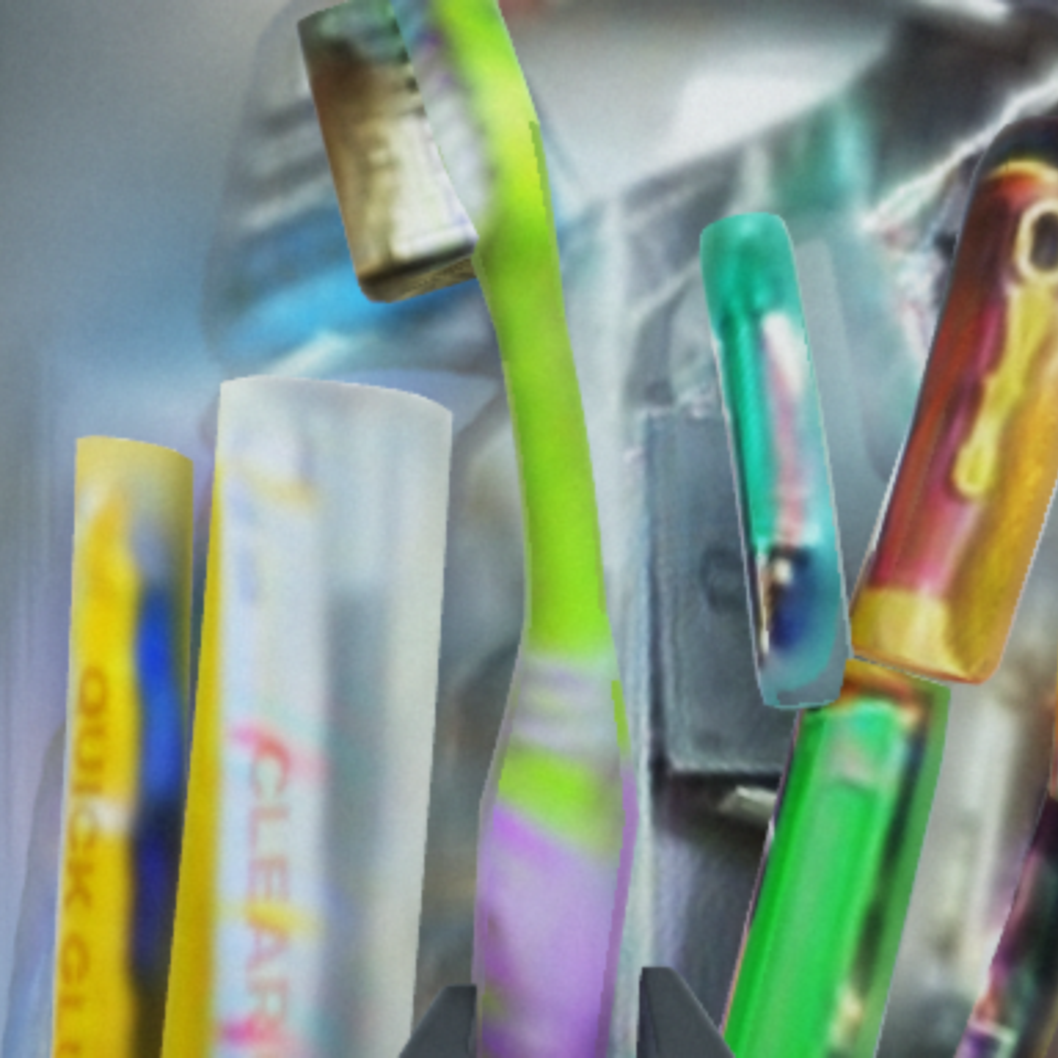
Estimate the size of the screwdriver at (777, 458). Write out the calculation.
True size ≈ 6.9 cm
Opposite edges: (743, 213), (812, 707)
Apparent size = √((812 - 743)² + (707 - 213)²) = 499 px
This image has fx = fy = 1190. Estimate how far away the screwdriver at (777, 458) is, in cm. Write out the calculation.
Distance from the camera = focal length · true size / apparent size = 1190 · 6.9 / 499 = 16.5 cm
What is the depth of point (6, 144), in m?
0.18
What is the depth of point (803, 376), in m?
0.17
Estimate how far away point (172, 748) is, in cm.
15.9
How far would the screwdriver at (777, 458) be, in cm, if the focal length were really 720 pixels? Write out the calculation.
Distance from the camera = focal length · true size / apparent size = 720 · 6.9 / 499 = 10.0 cm
